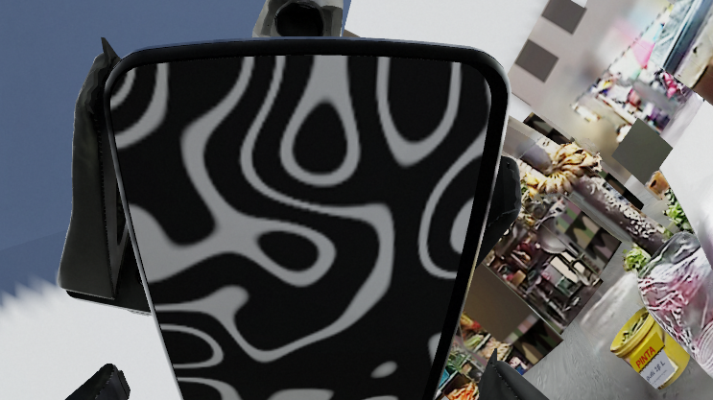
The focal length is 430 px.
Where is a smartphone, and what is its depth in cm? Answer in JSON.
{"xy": [260, 179], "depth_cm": 7.3}
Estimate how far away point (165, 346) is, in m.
0.095
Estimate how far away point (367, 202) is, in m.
0.078
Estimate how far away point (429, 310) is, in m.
0.095
